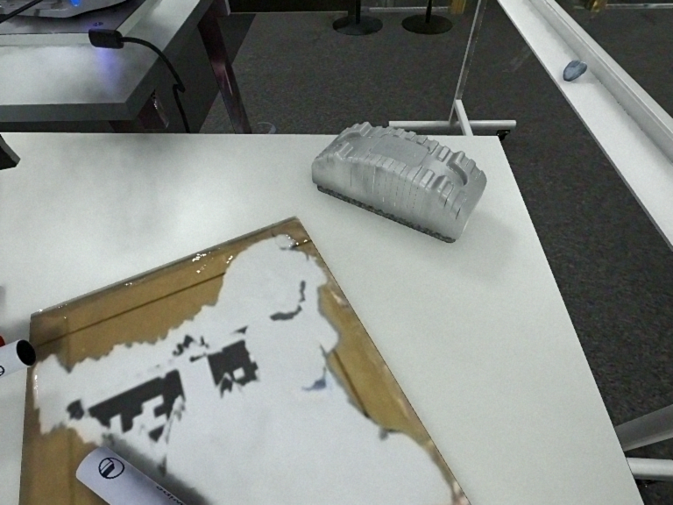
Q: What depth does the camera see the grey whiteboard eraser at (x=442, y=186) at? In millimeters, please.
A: 255
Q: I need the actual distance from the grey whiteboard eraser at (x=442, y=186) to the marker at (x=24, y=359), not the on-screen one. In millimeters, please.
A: 292
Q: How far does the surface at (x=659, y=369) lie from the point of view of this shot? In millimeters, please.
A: 942
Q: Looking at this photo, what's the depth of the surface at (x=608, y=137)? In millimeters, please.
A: 483
